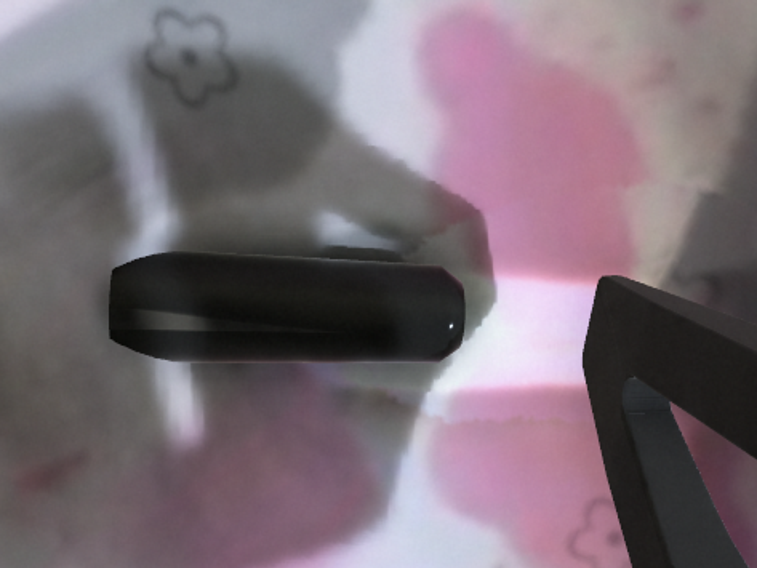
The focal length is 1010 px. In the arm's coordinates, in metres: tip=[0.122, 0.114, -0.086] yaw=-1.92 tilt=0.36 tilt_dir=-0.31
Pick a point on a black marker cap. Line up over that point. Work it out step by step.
Black marker cap: at (314, 309)
Going straight down, the gripper lands at: (271, 306)
Gap right in the picture ≈ 0.006 m
Gap up in the picture ≈ 0.000 m
Picture right, in the arm's axes = (cos(yaw), sin(yaw)) = (cos(-1.92), sin(-1.92)) = (-0.342, -0.940)
Picture up, in the arm's axes = (-sin(yaw), cos(yaw)) = (0.940, -0.342)
Move = gap right × picture right + gap up × picture up = 0.006 × (-0.342, -0.940) + 0.000 × (0.940, -0.342) = (-0.002, -0.006) m
New position = tip + move = (0.122, 0.114) + (-0.002, -0.006) = (0.120, 0.108) m
Distance to move = √((-0.002)² + (-0.006)²) = 0.006 m
Lined up before moving (within 0.02 m)? 0.006 < 0.02, so yes
